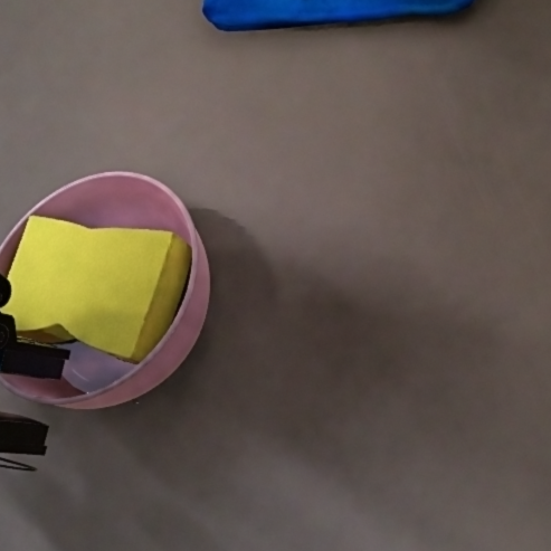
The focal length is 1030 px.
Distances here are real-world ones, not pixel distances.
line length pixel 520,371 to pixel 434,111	6.5 inches
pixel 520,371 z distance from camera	19.2 inches
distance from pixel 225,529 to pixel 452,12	12.4 inches
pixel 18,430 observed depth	20.1 inches
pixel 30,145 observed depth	27.3 inches
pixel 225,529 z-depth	20.2 inches
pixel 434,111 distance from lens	22.6 inches
